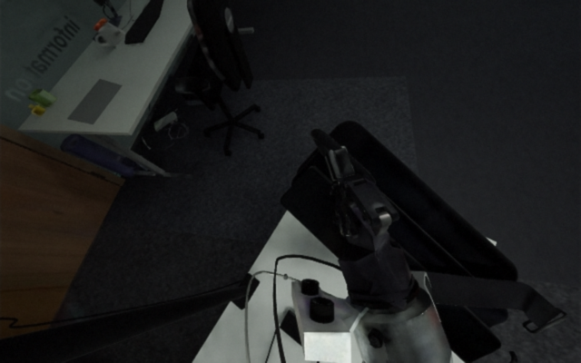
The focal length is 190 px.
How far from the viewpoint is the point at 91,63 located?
52.53 inches

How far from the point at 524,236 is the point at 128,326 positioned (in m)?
1.93

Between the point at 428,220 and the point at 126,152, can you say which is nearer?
the point at 428,220

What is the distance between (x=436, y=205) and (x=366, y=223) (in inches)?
10.12

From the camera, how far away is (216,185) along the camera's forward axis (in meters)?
1.66

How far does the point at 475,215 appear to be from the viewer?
1285 mm

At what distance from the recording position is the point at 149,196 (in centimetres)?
171.5

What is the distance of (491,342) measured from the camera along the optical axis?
31.3 cm

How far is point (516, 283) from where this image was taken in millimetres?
309

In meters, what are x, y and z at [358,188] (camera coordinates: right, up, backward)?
(0.069, -0.007, -0.194)

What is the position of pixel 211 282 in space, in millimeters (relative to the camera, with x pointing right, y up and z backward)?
(-553, -713, -1349)

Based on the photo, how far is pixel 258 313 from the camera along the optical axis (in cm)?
58.4

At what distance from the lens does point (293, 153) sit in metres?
1.68

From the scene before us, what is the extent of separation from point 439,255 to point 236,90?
1.29 m

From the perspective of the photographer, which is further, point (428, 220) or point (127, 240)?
point (127, 240)

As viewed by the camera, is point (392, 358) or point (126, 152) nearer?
point (392, 358)

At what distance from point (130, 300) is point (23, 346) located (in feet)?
5.63
